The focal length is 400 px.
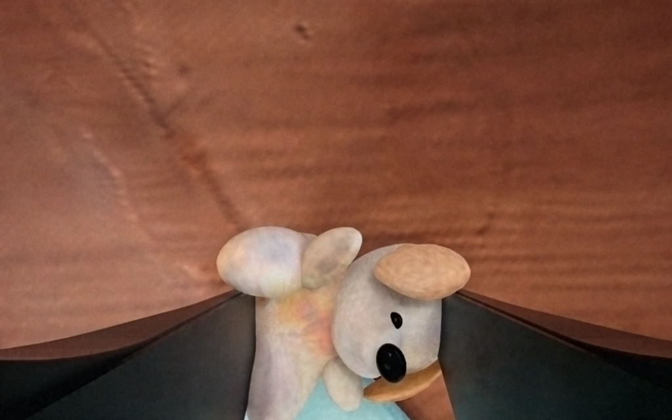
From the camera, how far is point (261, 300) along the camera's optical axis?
0.325 ft

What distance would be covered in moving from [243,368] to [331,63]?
0.095 meters

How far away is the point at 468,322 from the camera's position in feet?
0.268

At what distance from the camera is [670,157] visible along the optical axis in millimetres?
136

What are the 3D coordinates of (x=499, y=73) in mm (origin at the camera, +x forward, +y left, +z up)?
(131, -54, 45)

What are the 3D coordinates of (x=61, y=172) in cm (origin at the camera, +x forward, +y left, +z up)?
(13.5, 9.4, 1.3)

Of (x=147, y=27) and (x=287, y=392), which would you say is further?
(x=147, y=27)

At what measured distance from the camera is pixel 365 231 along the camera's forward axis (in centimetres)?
14.0

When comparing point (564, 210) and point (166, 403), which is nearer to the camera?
point (166, 403)

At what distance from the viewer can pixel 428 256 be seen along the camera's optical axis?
94mm

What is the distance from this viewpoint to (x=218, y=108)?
13.2cm

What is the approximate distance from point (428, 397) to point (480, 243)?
63 mm

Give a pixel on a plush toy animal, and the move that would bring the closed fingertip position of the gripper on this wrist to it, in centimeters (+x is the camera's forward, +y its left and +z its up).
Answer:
(327, 319), offset (-1.4, 0.4, -0.3)

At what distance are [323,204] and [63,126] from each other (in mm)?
90

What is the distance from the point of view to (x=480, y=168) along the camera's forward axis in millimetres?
136

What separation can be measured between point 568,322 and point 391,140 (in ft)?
0.283

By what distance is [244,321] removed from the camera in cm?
8.9

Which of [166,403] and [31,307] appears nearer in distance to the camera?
[166,403]
